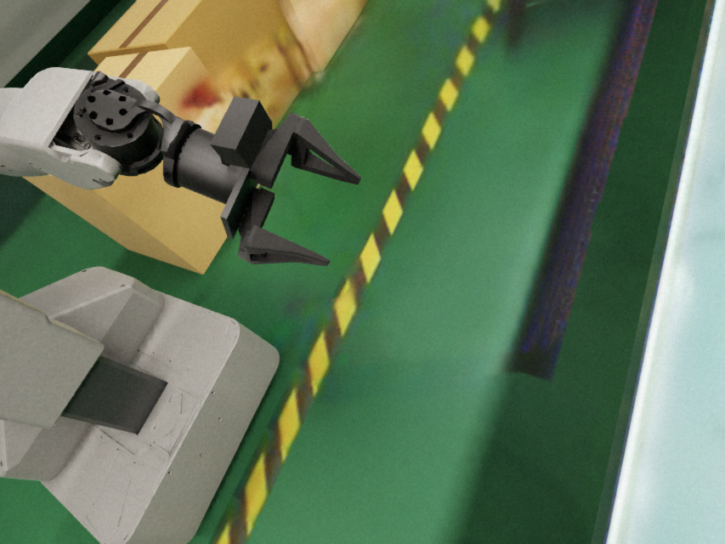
Could you estimate how far point (451, 484) is from the camera?
Options: 84.5cm | 43.2cm

84.5cm

What's the distance to point (647, 102) from the camera position?
Options: 67.7cm | 23.4cm | 39.8cm | 115.2cm

115.2cm

Identify whichever of point (673, 39) and point (324, 448) lies farther from the camera.
Options: point (673, 39) | point (324, 448)

point (673, 39)

Which object, point (77, 116) or point (122, 348), has more distance to the camera?
Options: point (77, 116) | point (122, 348)

point (122, 348)

